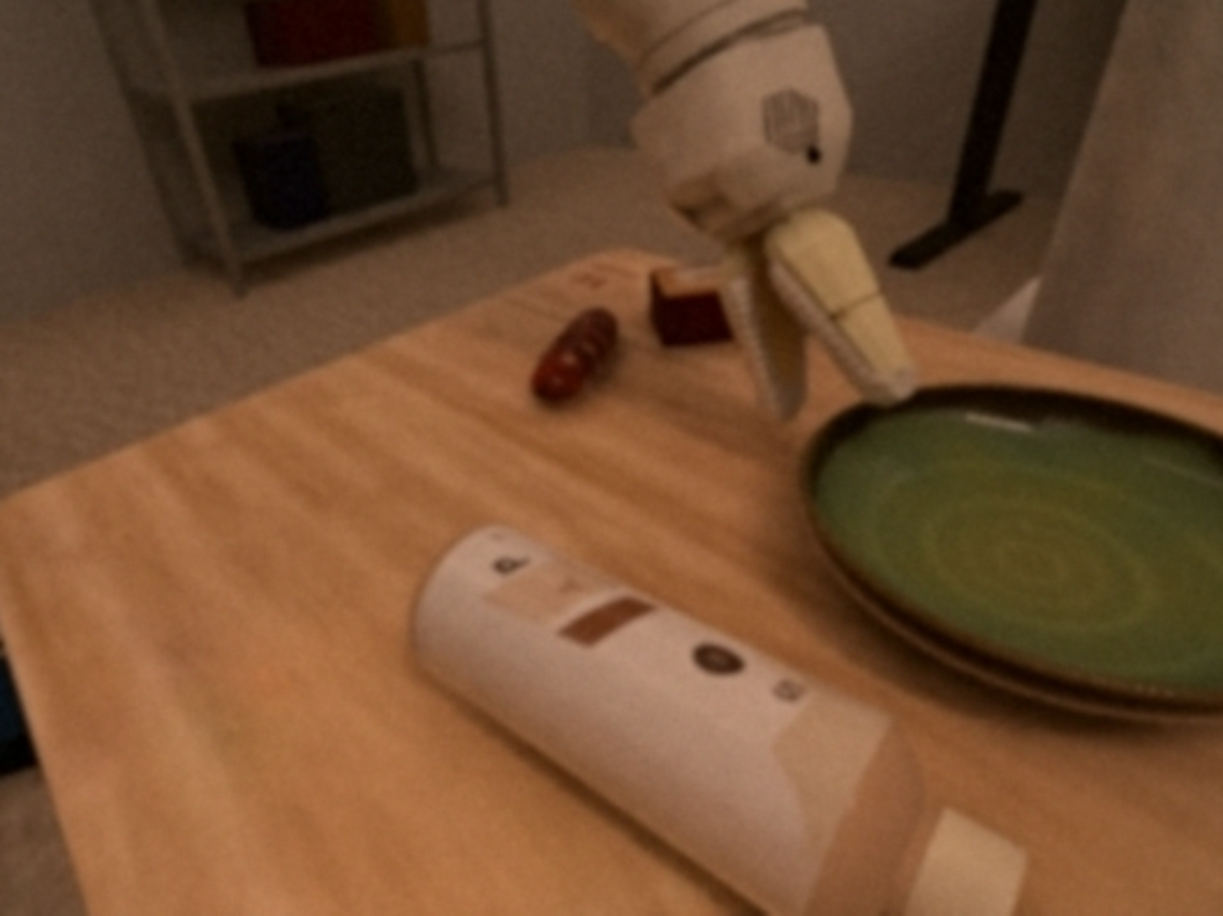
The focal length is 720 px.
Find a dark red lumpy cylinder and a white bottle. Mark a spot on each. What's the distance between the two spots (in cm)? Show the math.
Dark red lumpy cylinder: pixel (590, 352), depth ≈ 50.7 cm
White bottle: pixel (562, 644), depth ≈ 24.4 cm
Difference across the image ≈ 14.1 cm
Depth difference = 50.7 − 24.4 = 26.3 cm
Distance = √(difference across the image² + depth difference²) = √(14.1² + 26.3²) = 29.8 cm
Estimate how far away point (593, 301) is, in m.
0.645
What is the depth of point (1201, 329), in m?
0.570
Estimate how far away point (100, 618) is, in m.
0.369
